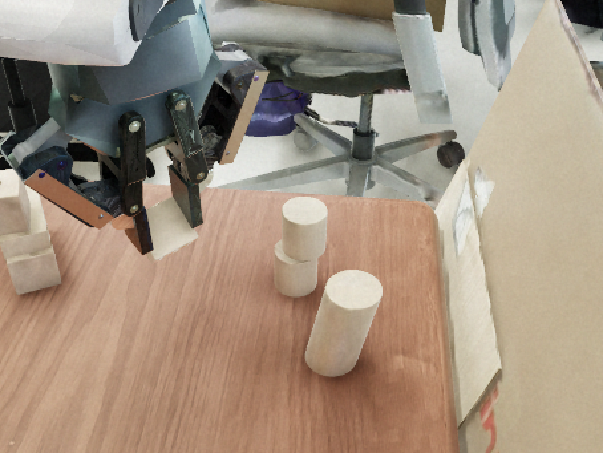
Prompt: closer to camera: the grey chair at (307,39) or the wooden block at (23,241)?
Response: wooden block

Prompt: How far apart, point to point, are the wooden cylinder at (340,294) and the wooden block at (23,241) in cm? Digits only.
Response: 20.7

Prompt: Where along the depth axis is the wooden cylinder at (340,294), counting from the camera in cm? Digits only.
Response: 40.2

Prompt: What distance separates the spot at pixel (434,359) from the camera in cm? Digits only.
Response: 44.5

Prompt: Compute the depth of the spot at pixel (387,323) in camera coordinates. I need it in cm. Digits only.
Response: 46.8

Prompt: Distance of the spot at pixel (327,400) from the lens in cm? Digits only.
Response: 42.0

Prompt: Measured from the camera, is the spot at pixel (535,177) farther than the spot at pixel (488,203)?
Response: no

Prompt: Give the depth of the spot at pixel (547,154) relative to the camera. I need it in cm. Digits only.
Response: 42.3

